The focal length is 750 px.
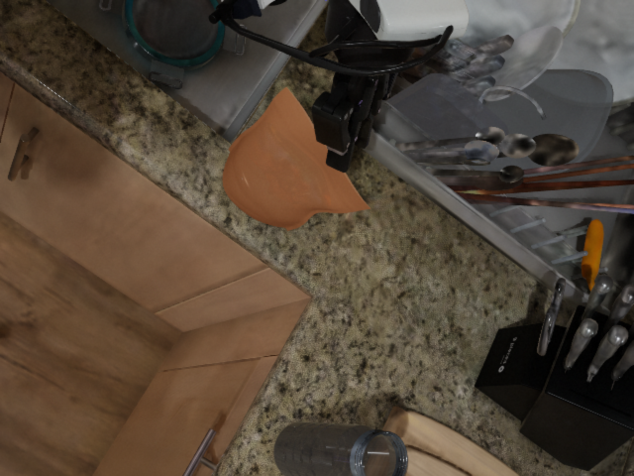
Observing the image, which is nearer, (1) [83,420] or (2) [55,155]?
(2) [55,155]

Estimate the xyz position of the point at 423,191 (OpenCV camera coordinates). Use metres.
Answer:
(0.142, -0.062, 1.002)

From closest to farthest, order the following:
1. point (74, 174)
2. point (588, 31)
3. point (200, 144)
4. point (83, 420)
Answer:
point (200, 144) → point (588, 31) → point (74, 174) → point (83, 420)

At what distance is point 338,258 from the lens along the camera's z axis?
0.978 meters

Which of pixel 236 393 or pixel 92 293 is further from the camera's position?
pixel 92 293

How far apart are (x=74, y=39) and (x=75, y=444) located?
1003 millimetres

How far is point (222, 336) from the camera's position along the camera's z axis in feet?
4.377

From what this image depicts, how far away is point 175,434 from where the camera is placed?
1.198 meters

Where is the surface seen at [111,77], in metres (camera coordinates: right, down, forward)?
(-0.243, -0.189, 0.887)

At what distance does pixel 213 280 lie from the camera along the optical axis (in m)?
1.218

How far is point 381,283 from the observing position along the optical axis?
3.282 ft

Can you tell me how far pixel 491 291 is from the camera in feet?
3.546

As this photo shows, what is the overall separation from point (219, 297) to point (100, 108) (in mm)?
490

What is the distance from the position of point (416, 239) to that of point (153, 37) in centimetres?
47.3

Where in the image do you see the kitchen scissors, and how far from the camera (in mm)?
[542, 345], 882 mm

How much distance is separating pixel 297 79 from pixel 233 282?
34.8cm

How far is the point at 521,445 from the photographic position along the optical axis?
41.42 inches

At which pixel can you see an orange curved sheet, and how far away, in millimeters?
(266, 173), 830 millimeters

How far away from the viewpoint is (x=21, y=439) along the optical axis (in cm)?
154.3
